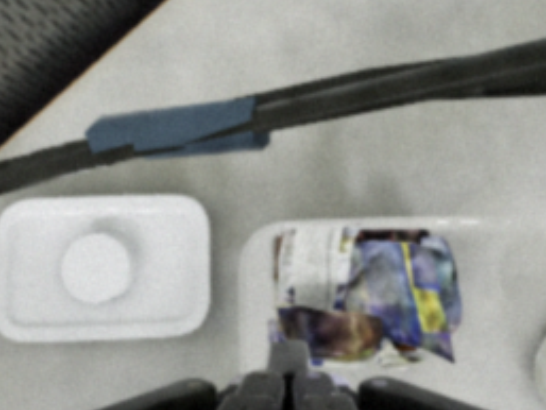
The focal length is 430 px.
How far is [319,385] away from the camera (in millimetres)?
123

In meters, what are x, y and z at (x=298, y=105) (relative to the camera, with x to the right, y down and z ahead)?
(0.004, -0.014, 0.057)

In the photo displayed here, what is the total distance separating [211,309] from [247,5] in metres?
0.265

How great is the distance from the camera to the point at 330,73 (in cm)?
36.8

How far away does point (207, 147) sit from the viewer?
0.064 m

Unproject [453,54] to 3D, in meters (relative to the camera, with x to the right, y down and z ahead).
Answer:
(0.162, -0.136, 0.365)

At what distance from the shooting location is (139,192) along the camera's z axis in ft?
1.214

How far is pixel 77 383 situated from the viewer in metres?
0.369

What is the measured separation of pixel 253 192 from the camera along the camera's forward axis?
1.205 ft

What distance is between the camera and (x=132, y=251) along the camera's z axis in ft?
1.111

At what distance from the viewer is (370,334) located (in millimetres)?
274

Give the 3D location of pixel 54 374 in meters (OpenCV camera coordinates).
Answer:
(-0.175, 0.134, 0.369)

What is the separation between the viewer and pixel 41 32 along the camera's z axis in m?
0.434
